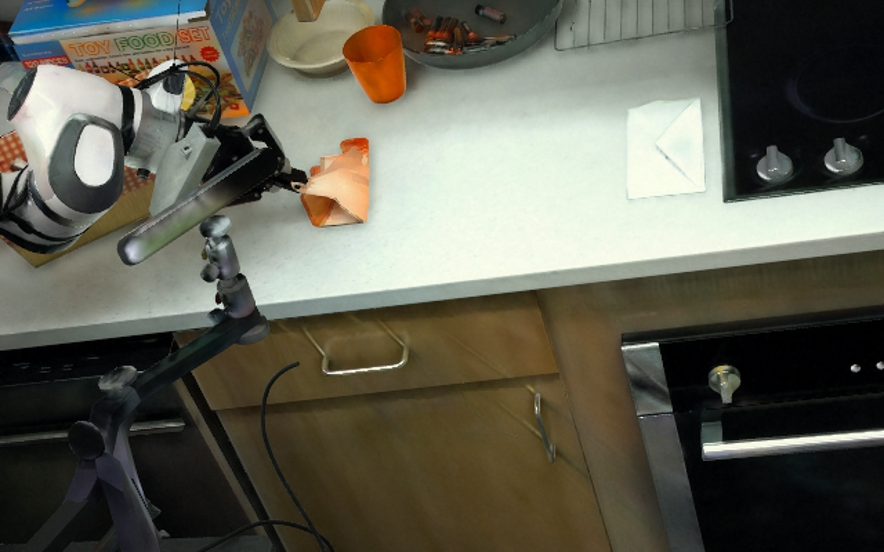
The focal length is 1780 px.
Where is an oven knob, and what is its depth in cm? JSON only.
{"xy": [721, 374], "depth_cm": 209.7}
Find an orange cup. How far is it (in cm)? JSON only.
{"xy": [375, 57], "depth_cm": 233.0}
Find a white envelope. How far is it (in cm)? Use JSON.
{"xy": [678, 131], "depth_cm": 212.7}
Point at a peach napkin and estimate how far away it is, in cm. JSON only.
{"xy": [334, 203], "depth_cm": 218.9}
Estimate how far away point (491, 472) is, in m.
2.33
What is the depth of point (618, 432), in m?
2.26
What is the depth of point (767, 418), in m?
2.17
